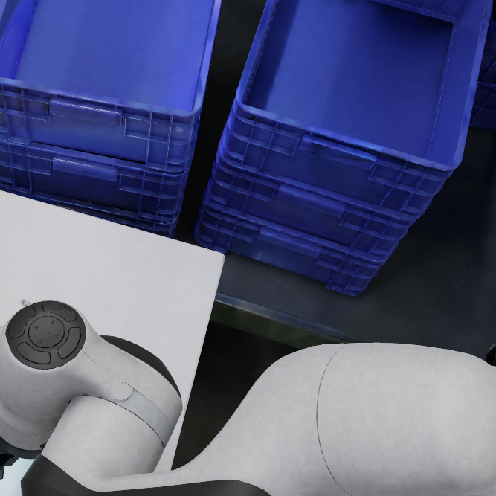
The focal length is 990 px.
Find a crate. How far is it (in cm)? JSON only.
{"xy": [109, 53], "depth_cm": 161.0}
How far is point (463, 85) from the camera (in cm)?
145.3
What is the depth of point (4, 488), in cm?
132.2
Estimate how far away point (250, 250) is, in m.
1.760
